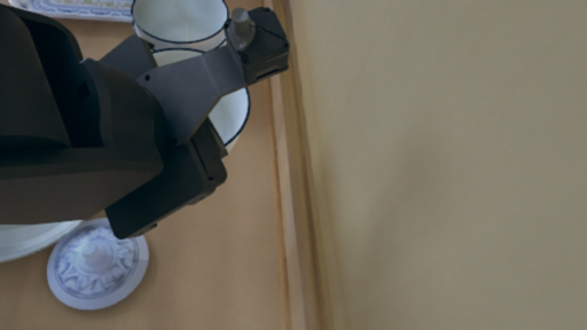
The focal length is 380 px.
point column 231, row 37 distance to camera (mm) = 174
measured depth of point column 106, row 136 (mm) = 155
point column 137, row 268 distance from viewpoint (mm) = 357
